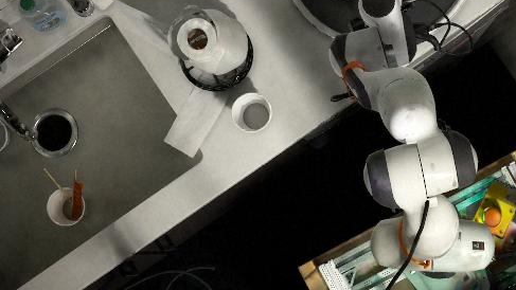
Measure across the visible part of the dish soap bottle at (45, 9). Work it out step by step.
Actual size ≈ 9.2 cm
Edge pixels: (24, 20), (61, 2)
Apparent size = sqrt((61 - 24)^2 + (20 - 2)^2) = 41 px
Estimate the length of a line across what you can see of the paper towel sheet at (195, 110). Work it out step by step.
Actual size ≈ 8.1 cm
Edge pixels: (184, 104), (215, 121)
Apparent size = sqrt((215 - 184)^2 + (121 - 104)^2) = 35 px
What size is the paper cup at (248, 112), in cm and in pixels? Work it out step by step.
Actual size ≈ 9.8 cm
Edge pixels: (230, 112), (272, 112)
Apparent size = 272 - 230 = 42 px
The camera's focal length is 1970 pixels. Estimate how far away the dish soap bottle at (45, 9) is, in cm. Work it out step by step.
Depth = focal length * actual size / apparent size = 1970 * 9.2 / 41 = 442.0 cm
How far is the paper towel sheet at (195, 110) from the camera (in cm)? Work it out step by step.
Depth = focal length * actual size / apparent size = 1970 * 8.1 / 35 = 455.9 cm
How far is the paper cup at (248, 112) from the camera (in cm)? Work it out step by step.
Depth = focal length * actual size / apparent size = 1970 * 9.8 / 42 = 459.7 cm
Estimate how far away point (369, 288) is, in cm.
444.0
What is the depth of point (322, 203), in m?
5.275
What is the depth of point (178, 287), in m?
5.278
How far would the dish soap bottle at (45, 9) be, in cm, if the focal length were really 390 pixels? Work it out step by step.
Depth = focal length * actual size / apparent size = 390 * 9.2 / 41 = 87.5 cm
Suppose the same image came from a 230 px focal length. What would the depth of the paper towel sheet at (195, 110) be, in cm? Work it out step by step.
Depth = focal length * actual size / apparent size = 230 * 8.1 / 35 = 53.2 cm
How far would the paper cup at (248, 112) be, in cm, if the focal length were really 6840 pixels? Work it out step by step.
Depth = focal length * actual size / apparent size = 6840 * 9.8 / 42 = 1596.0 cm
